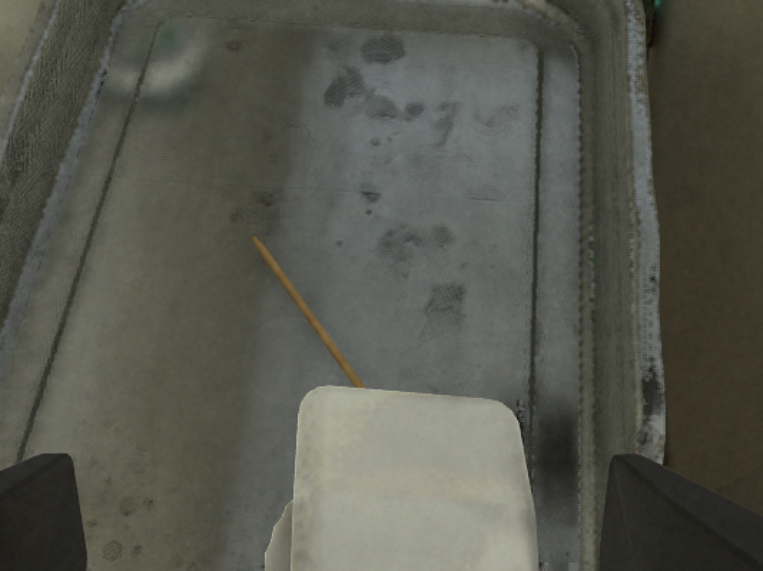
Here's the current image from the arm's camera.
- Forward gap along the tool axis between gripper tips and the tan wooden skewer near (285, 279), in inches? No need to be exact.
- Around 10 in.
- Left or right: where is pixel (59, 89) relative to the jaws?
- Left.
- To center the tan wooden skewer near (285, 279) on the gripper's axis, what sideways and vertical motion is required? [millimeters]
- 31 mm left and 85 mm down.
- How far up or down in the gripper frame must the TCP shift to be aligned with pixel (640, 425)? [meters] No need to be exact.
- 0.10 m down.
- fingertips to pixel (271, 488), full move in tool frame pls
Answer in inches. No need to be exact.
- 1 in left, 5 in down and 7 in forward.
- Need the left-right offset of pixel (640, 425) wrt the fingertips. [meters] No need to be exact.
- 0.09 m right.
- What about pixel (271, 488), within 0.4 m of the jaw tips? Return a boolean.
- True
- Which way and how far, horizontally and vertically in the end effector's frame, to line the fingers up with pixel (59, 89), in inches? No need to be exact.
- 5 in left and 1 in down.
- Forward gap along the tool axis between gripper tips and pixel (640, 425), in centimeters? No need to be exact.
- Around 18 cm.
